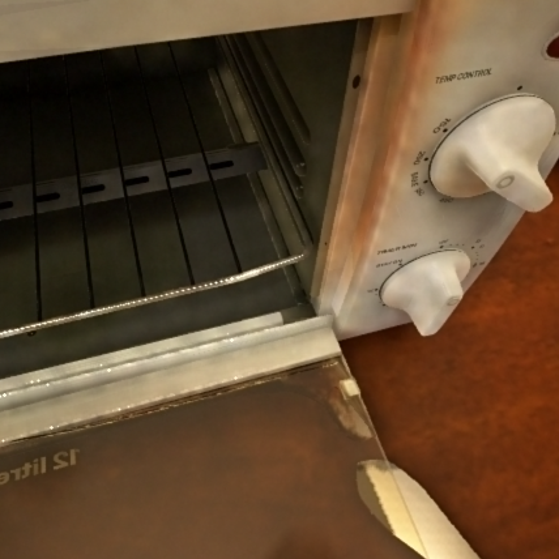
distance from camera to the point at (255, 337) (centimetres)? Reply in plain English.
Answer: It's 23.8 centimetres away.
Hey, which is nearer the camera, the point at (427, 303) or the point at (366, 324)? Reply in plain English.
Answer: It's the point at (427, 303).
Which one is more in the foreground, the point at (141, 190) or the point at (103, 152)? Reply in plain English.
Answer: The point at (141, 190), it seems.
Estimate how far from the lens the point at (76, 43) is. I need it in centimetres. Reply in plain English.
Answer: 10.2 centimetres.
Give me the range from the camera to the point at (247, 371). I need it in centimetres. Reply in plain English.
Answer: I'd say 23.5 centimetres.
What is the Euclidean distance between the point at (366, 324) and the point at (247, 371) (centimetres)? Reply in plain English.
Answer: It's about 5.9 centimetres.
